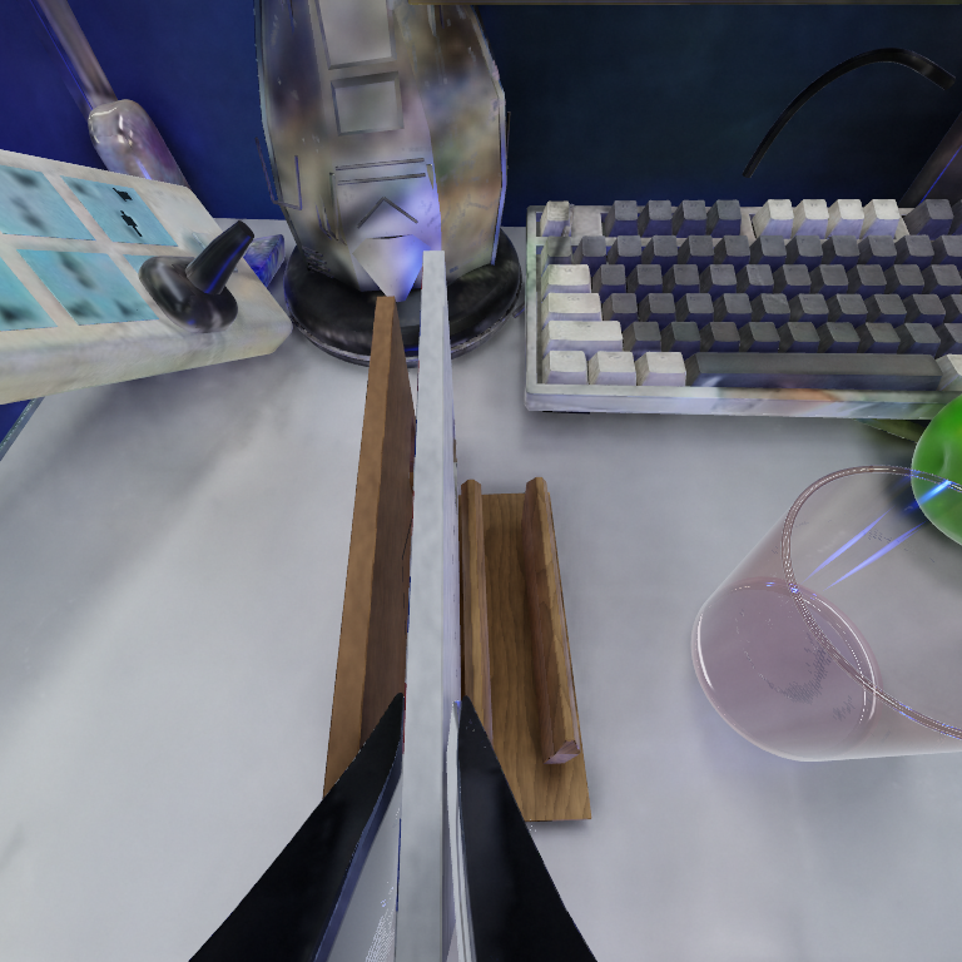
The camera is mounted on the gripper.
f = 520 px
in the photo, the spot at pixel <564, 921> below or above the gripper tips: Below
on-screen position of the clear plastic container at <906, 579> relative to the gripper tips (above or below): Above
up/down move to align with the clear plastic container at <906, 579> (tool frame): Down: 2.5 centimeters
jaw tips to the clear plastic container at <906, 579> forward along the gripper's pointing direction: 8.0 centimeters
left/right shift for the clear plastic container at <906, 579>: Right: 16.5 centimeters
